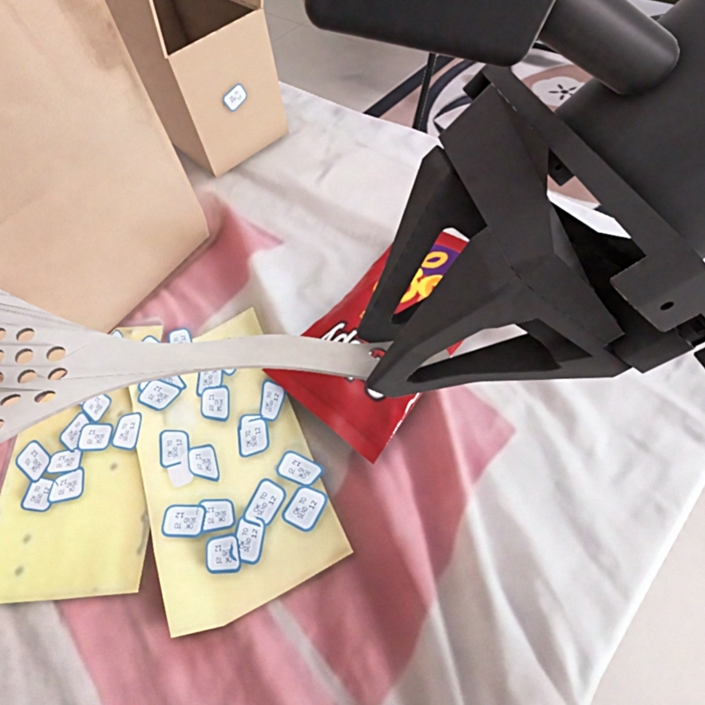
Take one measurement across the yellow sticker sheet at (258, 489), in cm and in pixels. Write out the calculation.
Real size ≈ 12.1 cm
Edge pixels: (148, 511), (320, 477)
Size in pixels = √((320 − 148)² + (511 − 477)²) = 175 px
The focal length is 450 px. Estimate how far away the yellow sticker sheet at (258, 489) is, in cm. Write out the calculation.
Depth = focal length × real size ÷ size in pixels = 450 × 12.1 ÷ 175 = 31.1 cm
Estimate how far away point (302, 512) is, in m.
0.29
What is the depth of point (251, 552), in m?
0.28
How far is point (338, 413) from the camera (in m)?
0.31
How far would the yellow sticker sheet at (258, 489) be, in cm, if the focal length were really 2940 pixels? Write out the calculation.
Depth = focal length × real size ÷ size in pixels = 2940 × 12.1 ÷ 175 = 203.3 cm
